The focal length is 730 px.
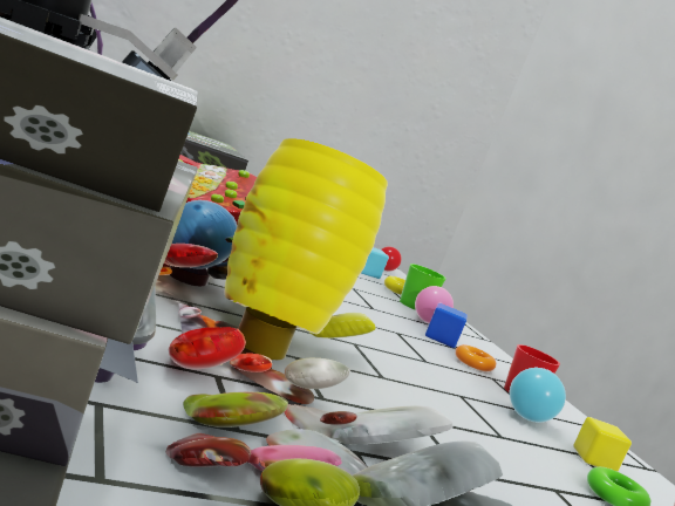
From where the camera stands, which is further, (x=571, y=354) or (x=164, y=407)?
(x=571, y=354)

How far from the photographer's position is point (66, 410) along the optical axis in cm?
22.5

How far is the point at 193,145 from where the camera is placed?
99.7 cm

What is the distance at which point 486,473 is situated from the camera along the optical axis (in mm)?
369

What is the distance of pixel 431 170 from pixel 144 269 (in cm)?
110.3

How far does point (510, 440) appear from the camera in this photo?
0.550 meters

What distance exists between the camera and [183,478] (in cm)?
33.4

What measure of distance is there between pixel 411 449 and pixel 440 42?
912mm

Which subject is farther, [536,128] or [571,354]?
[571,354]

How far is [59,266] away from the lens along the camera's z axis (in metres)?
0.222

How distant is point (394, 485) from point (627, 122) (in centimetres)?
122.7

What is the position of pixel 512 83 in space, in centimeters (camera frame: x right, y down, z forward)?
(30.9, -29.9, 129.6)

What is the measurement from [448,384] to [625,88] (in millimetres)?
959

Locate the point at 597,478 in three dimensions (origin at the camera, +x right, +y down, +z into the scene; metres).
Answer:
(0.178, 0.155, 0.506)

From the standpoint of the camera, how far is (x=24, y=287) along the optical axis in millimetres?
222

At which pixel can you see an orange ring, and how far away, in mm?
[470,354], 709 mm

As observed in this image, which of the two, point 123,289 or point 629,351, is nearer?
point 123,289

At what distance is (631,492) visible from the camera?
496 millimetres
